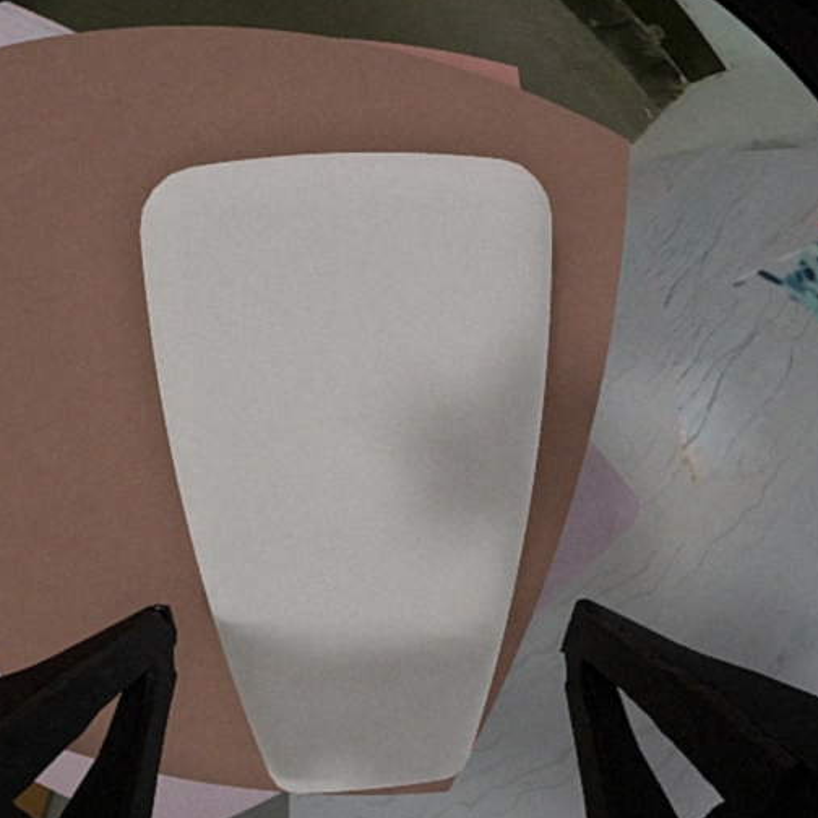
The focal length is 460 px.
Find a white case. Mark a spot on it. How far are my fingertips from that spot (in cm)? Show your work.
Where the fingertips would meet: at (369, 636), depth ≈ 9.2 cm
White case: at (340, 377), depth ≈ 6.9 cm
Ahead = object depth - fingertip depth = 6.9 - 9.2 = -2.3 cm
Right of the fingertips ≈ -0.6 cm
Down from the fingertips ≈ -5.1 cm
Distance = √(ahead² + right² + down²) = √((-2.3)² + (-0.6)² + (-5.1)²) = 5.6 cm
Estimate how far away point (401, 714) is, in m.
0.10
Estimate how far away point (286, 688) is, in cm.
9.7
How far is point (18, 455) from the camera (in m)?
0.09
